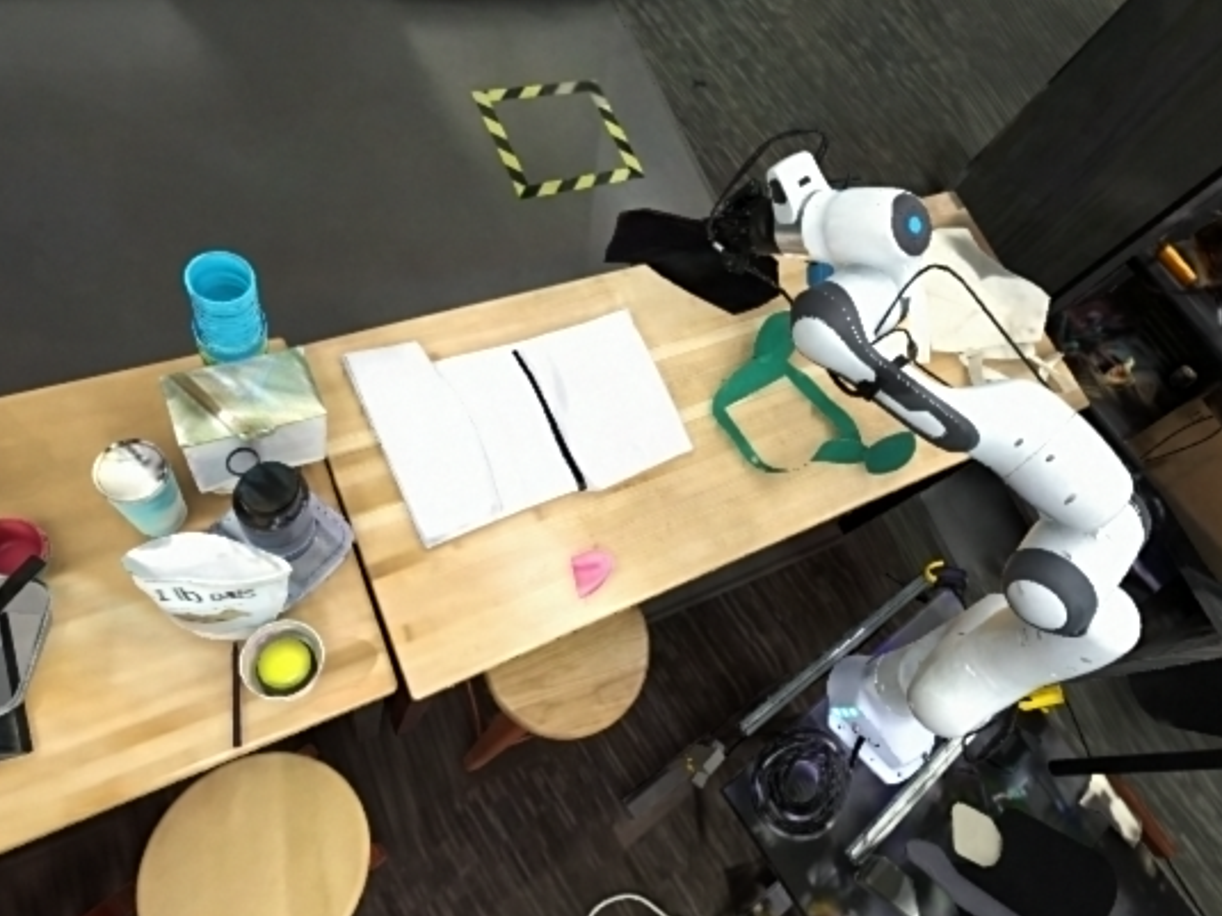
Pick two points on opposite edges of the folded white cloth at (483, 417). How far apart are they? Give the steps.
Actual span ≈ 50.0 cm
Opposite edges: (384, 451), (653, 360)
Span in pixels = √((653 - 384)² + (451 - 360)²) = 284 px
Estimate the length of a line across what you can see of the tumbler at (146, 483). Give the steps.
Actual span ≈ 8.9 cm
Opposite edges: (119, 511), (168, 461)
Span in pixels = √((168 - 119)² + (511 - 461)²) = 70 px
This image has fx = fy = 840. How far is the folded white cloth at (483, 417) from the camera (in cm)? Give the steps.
Distance = focal length · actual span / span in pixels = 840 · 50.0 / 284 = 147.9 cm
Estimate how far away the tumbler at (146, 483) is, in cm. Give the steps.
Distance = focal length · actual span / span in pixels = 840 · 8.9 / 70 = 106.8 cm
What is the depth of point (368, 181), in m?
2.739
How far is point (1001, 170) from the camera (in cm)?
214.9
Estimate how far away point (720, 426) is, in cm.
157.0
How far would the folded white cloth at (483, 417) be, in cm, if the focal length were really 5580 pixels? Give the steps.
Distance = focal length · actual span / span in pixels = 5580 · 50.0 / 284 = 982.4 cm
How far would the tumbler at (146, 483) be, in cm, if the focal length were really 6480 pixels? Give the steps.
Distance = focal length · actual span / span in pixels = 6480 · 8.9 / 70 = 823.9 cm
